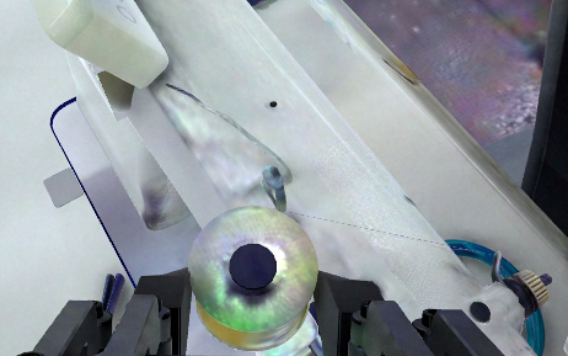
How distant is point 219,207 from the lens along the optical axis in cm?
35.2

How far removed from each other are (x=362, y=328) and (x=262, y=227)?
0.206 feet

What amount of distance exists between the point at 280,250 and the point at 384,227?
117 millimetres

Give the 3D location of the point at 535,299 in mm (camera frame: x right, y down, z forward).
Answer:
(101, 49, 316)

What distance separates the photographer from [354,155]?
34.8 cm

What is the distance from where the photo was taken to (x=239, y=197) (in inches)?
13.54

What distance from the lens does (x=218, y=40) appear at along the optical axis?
1.275 ft

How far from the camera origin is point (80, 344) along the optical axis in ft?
0.458

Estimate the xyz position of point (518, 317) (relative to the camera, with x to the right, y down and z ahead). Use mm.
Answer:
(93, 55, 310)

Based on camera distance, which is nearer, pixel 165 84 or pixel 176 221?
pixel 165 84

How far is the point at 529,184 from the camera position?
2.915 ft

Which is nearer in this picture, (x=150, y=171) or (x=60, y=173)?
(x=150, y=171)

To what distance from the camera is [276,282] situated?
0.216m

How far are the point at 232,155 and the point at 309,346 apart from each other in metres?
0.101

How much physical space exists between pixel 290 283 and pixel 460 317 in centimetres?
7.1

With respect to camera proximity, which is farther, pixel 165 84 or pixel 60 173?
pixel 60 173

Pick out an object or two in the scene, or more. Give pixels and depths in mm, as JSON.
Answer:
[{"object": "yellowish thread spool", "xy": [251, 291], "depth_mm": 215}]

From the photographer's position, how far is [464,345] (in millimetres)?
139
